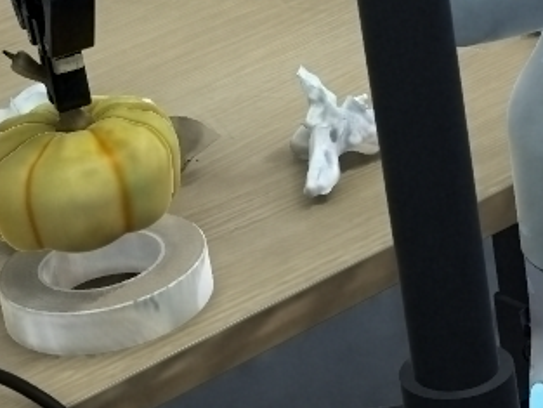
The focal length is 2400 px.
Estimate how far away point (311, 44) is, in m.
1.826
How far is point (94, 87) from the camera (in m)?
1.820
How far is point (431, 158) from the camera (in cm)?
86.3
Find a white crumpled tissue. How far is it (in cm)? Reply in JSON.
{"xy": [347, 127], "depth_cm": 159.4}
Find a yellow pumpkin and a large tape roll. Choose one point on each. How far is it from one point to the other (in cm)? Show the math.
Yellow pumpkin: at (37, 186), depth ≈ 139.3 cm
Large tape roll: at (99, 330), depth ≈ 141.9 cm
Difference in the image plane ≈ 9.3 cm
Depth difference = 141.9 - 139.3 = 2.6 cm
Distance = √(difference in the image plane² + depth difference²) = √(9.3² + 2.6²) = 9.7 cm
